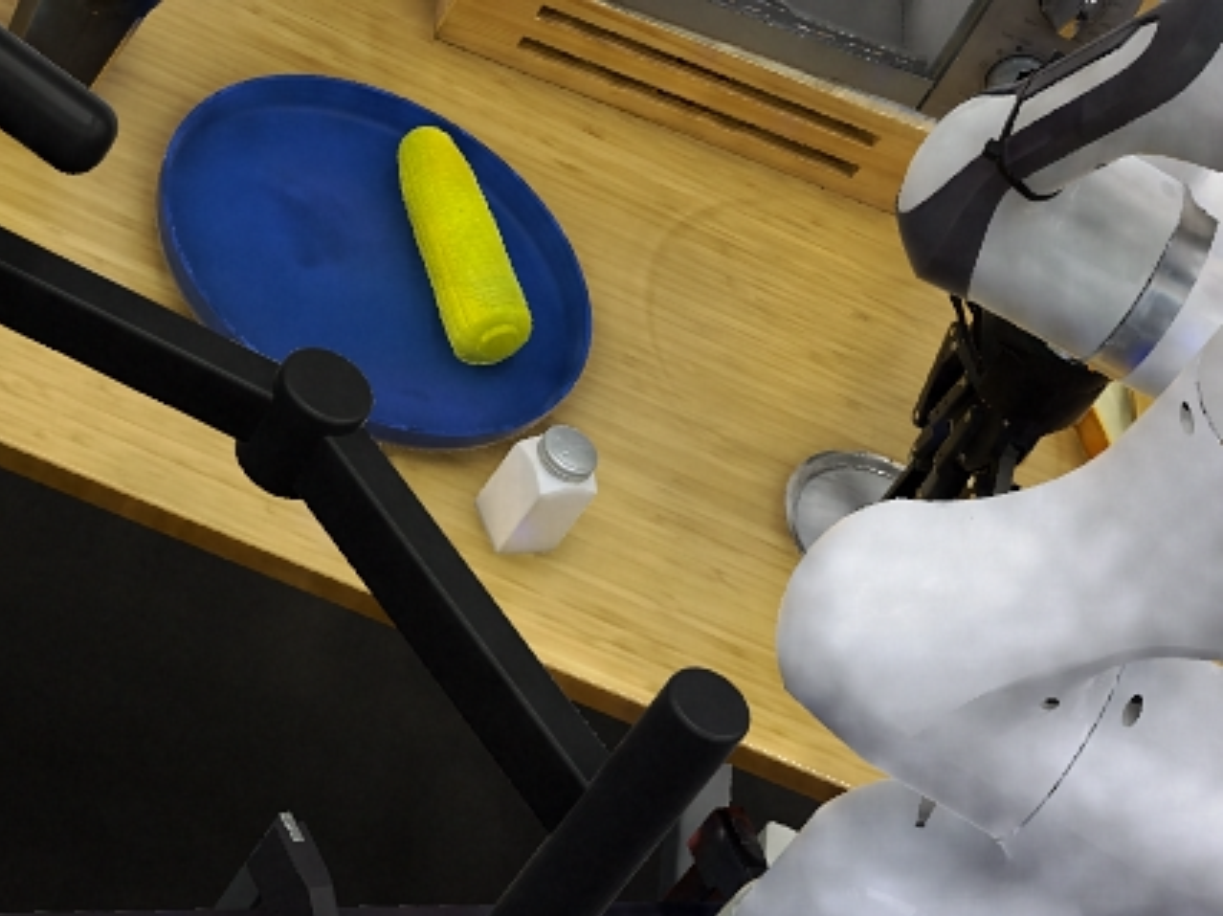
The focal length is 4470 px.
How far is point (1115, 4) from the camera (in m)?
2.46
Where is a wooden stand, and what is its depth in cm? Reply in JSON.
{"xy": [676, 104], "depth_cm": 250.5}
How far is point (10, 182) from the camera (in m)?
2.25
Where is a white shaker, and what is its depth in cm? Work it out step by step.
Pixel: (512, 498)
Edges: (494, 549), (582, 434)
Apparent size = √((582 − 494)² + (549 − 434)²) = 145 px
True size ≈ 7.6 cm
Distance from the camera = focal length × true size / apparent size = 4470 × 7.6 / 145 = 234.3 cm
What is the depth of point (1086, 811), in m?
1.82
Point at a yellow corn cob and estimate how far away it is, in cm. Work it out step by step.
Pixel: (475, 254)
Edges: (422, 257), (498, 230)
Apparent size = √((498 − 422)² + (257 − 230)²) = 81 px
True size ≈ 4.2 cm
Distance from the camera = focal length × true size / apparent size = 4470 × 4.2 / 81 = 231.8 cm
